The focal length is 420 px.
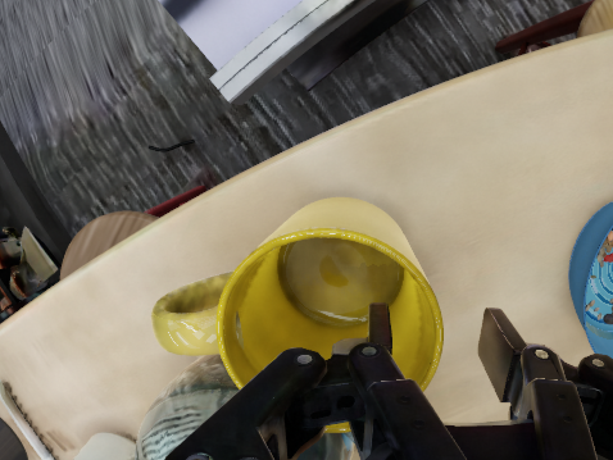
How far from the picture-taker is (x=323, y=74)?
1.061 meters

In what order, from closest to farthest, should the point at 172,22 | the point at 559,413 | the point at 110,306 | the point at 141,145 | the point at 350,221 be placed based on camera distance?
1. the point at 559,413
2. the point at 350,221
3. the point at 110,306
4. the point at 172,22
5. the point at 141,145

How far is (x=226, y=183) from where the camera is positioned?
0.817 ft

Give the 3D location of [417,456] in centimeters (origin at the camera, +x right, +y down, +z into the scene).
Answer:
(2.0, 4.2, 6.7)

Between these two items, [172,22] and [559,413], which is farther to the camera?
[172,22]

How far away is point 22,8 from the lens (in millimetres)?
1217

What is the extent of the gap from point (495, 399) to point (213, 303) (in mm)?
202

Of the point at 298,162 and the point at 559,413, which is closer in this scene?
the point at 559,413

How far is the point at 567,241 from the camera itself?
22.5 cm

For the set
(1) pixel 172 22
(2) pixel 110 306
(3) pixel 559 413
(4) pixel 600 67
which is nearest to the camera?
(3) pixel 559 413

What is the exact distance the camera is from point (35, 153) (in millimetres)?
1335

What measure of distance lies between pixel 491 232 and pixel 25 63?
1699mm

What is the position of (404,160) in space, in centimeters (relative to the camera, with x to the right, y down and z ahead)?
(5.5, -4.0, 23.0)

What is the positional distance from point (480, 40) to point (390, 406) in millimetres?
1222

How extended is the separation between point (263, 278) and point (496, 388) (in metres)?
0.124

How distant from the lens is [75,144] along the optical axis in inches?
51.26

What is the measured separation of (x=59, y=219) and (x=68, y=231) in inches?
2.29

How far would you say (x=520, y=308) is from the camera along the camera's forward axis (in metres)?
0.238

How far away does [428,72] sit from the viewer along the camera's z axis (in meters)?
1.093

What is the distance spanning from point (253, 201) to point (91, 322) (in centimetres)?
16.0

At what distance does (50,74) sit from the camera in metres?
1.259

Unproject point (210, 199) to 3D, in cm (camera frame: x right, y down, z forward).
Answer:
(-5.8, -1.9, 25.1)

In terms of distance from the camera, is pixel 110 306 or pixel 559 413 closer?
pixel 559 413
